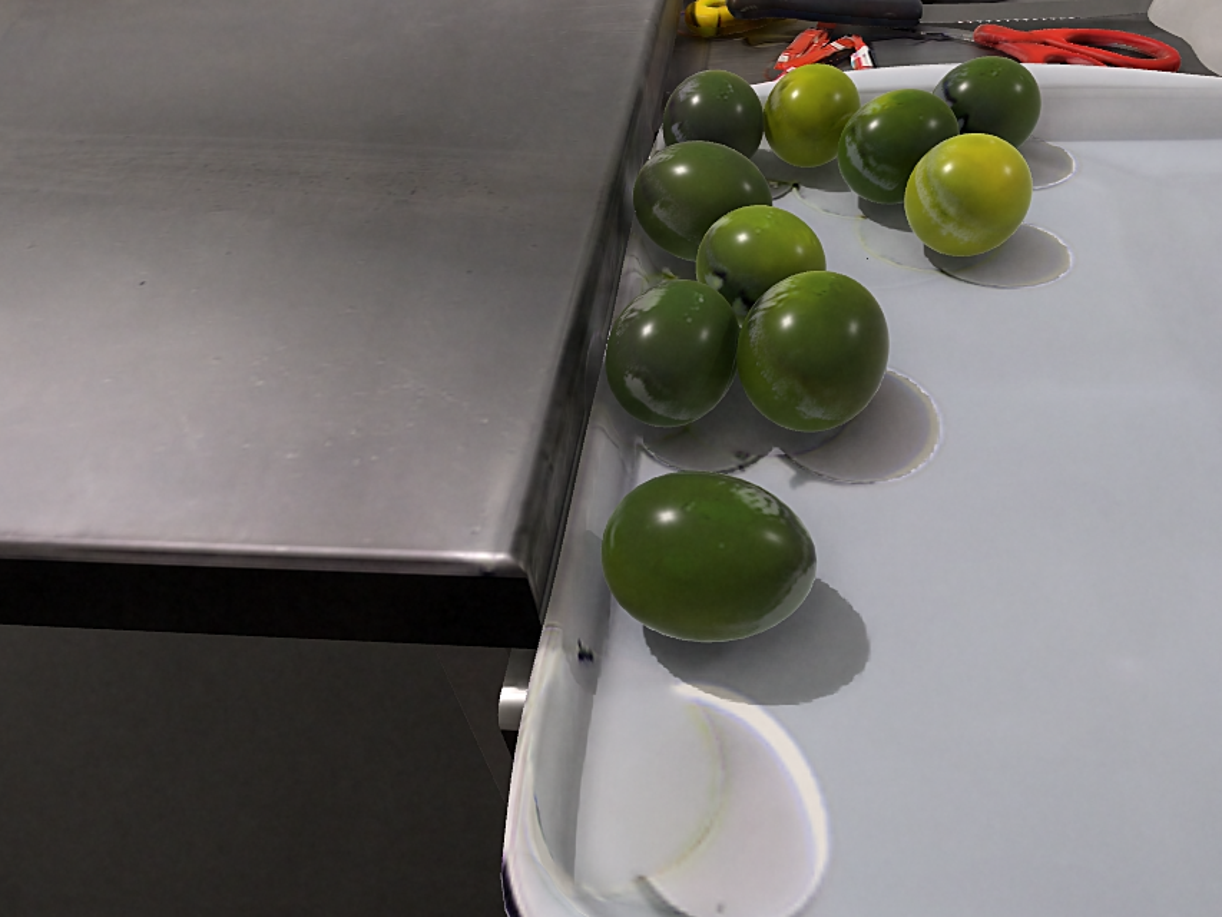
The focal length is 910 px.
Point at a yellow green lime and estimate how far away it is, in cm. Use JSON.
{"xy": [956, 199], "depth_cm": 35.6}
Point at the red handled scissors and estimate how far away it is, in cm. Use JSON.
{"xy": [1022, 43], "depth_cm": 52.4}
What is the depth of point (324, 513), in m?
0.260
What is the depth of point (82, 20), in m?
0.565
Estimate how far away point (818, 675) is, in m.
0.253
